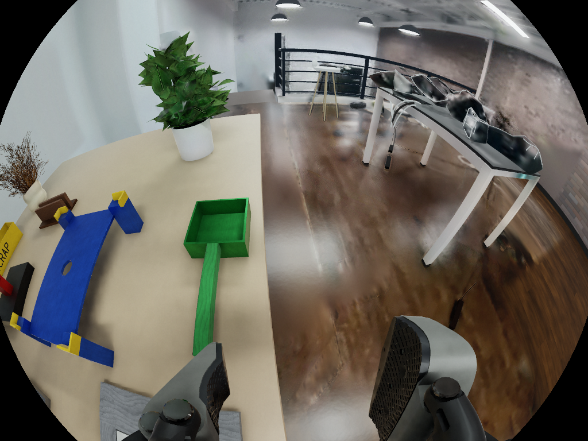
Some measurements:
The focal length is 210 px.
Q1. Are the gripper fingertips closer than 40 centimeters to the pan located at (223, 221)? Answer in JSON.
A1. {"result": true}

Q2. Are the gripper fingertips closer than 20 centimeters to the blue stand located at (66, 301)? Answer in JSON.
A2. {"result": false}

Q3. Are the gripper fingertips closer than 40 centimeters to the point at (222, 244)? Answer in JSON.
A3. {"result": true}

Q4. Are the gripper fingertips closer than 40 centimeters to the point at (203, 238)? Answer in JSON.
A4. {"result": true}

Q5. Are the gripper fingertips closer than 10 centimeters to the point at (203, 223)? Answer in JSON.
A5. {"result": false}

